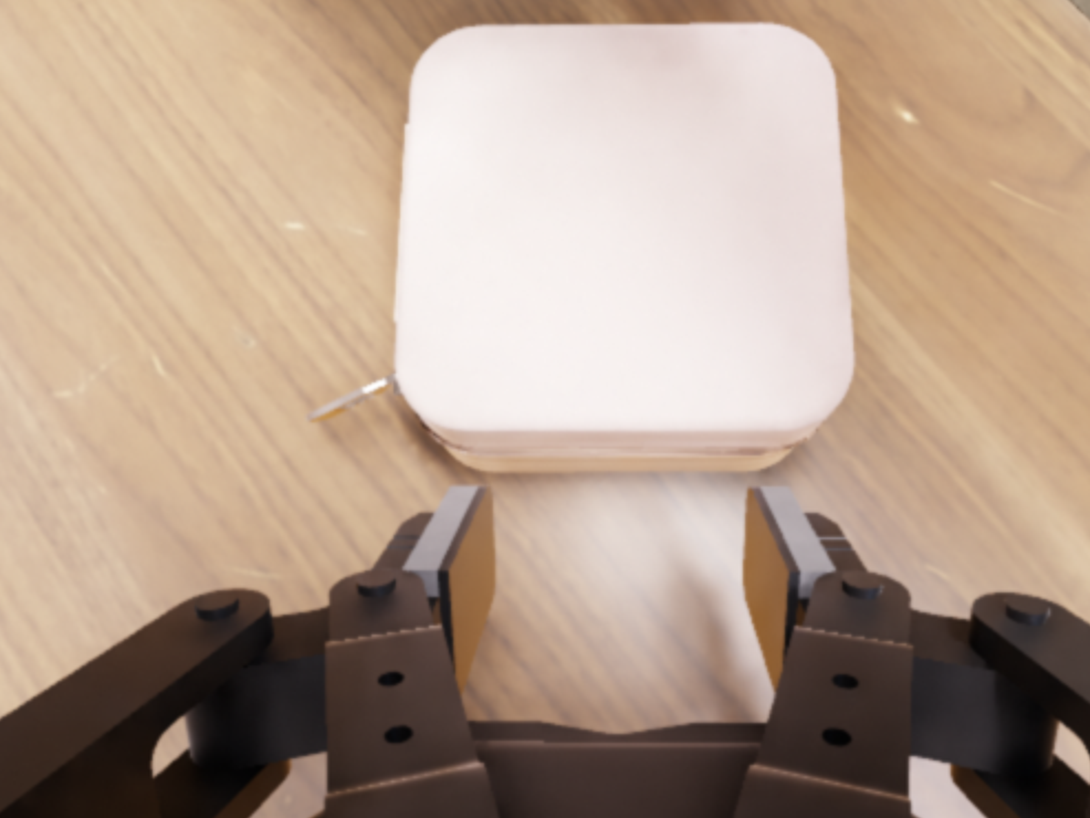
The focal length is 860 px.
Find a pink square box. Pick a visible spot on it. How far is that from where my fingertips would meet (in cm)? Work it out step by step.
Where the fingertips would meet: at (619, 546), depth ≈ 15.3 cm
Pink square box: at (589, 270), depth ≈ 18.5 cm
Forward = object depth − fingertip depth = 18.5 − 15.3 = 3.2 cm
Right of the fingertips ≈ -0.6 cm
Down from the fingertips ≈ -5.5 cm
Total distance = √(forward² + right² + down²) = √(3.2² + (-0.6)² + (-5.5)²) = 6.4 cm
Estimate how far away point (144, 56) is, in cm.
25.7
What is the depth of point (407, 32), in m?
0.258
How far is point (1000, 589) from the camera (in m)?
0.220
